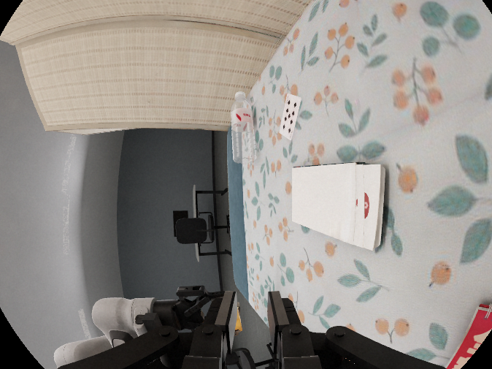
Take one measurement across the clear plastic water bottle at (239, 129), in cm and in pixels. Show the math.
Actual span ≈ 6.1 cm
Edge pixels: (231, 130), (253, 128)
Span in the image = √((253 - 231)² + (130 - 128)²) = 22 px
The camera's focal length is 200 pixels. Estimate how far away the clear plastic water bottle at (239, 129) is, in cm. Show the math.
Distance from the camera = focal length × actual span / span in the image = 200 × 6.1 / 22 = 55.5 cm
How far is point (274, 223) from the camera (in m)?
0.436
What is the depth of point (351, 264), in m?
0.215
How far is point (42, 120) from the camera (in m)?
0.553
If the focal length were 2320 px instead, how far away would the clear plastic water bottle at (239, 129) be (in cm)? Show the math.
Distance from the camera = focal length × actual span / span in the image = 2320 × 6.1 / 22 = 643.3 cm
